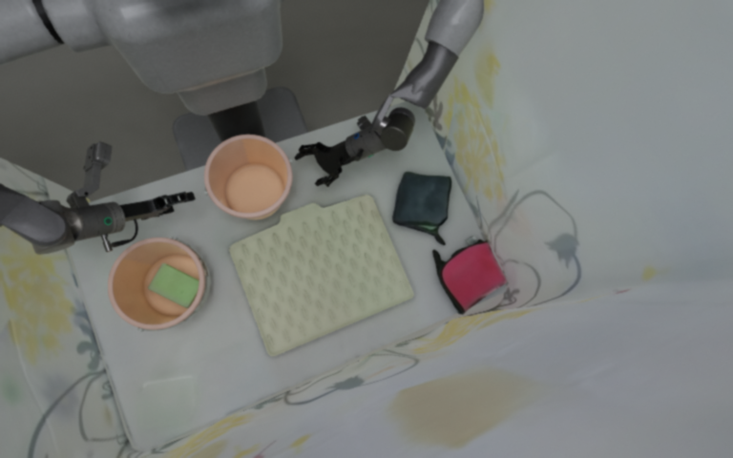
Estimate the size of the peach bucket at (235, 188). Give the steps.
Real size ≈ 19.4 cm
Edge pixels: (204, 176), (293, 176)
Apparent size = 293 - 204 = 89 px
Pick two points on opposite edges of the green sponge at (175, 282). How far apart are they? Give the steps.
Real size ≈ 7.1 cm
Edge pixels: (168, 299), (181, 271)
Apparent size = √((181 - 168)² + (299 - 271)²) = 31 px
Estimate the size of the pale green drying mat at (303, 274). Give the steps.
Real size ≈ 39.4 cm
Edge pixels: (247, 298), (390, 238)
Apparent size = √((390 - 247)² + (298 - 238)²) = 155 px
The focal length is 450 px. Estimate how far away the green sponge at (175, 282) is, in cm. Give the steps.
Depth = focal length · real size / apparent size = 450 · 7.1 / 31 = 103.1 cm
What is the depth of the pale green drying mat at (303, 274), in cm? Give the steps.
Depth = focal length · real size / apparent size = 450 · 39.4 / 155 = 114.4 cm
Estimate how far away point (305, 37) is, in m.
2.05
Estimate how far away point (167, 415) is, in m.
1.05
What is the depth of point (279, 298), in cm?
112.2
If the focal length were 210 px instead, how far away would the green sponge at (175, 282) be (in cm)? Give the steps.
Depth = focal length · real size / apparent size = 210 · 7.1 / 31 = 48.1 cm
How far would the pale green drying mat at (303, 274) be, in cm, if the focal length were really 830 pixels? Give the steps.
Depth = focal length · real size / apparent size = 830 · 39.4 / 155 = 211.0 cm
